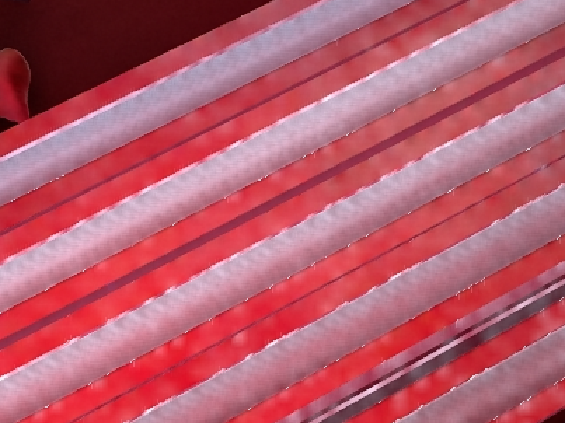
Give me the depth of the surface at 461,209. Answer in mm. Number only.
445
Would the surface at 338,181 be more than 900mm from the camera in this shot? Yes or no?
no
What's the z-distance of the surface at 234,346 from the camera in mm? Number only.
422
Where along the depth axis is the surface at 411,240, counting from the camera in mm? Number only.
440
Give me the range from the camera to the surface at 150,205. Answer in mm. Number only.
444
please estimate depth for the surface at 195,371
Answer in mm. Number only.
418
